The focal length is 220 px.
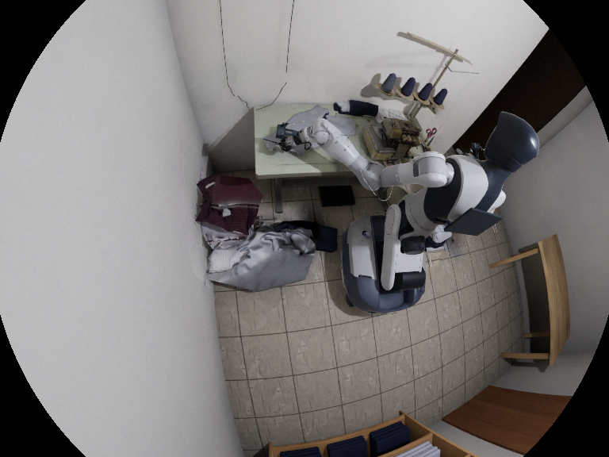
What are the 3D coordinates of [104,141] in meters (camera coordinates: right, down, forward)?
(-0.549, -0.238, 0.383)

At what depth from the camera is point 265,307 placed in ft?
4.949

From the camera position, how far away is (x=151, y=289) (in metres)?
0.636

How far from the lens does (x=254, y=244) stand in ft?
4.596

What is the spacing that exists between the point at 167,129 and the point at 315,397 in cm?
195.7

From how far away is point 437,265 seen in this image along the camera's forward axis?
1.810 m

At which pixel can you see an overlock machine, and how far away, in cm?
[392, 133], 102.8 cm

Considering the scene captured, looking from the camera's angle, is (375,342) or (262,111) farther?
(375,342)

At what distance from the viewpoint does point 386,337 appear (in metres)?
1.533

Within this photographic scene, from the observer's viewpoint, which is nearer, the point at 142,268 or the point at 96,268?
the point at 96,268

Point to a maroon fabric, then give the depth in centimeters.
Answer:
[235, 201], 131.8 centimeters

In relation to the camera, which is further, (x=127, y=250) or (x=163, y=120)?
(x=163, y=120)

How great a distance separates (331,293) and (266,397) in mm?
966

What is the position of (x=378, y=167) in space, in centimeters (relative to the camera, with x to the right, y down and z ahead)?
(33.2, -27.5, 91.2)

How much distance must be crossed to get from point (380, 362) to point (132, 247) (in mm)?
1793

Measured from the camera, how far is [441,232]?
5.845 ft

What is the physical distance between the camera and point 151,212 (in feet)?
2.264

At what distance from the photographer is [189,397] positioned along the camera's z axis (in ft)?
2.207

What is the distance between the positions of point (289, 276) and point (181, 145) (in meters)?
1.050
